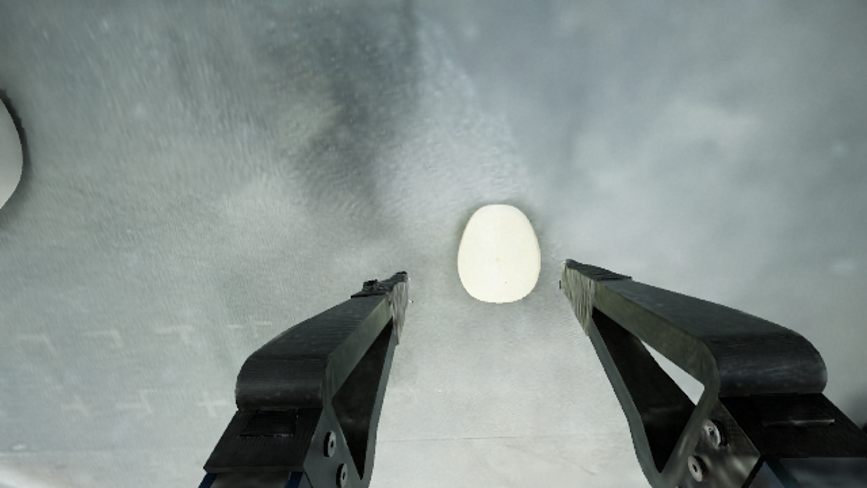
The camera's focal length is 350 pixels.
How big is the sideways gap from the hand to the small pale food morsel, and which way in cm?
0.5 cm to the right.

Which way to the spot at (847, 251) from the tool tip, left or right?
Right.

How much more must the gripper move forward for its fingers to be level with the small pale food morsel in cm?
Roughly 1.4 cm.

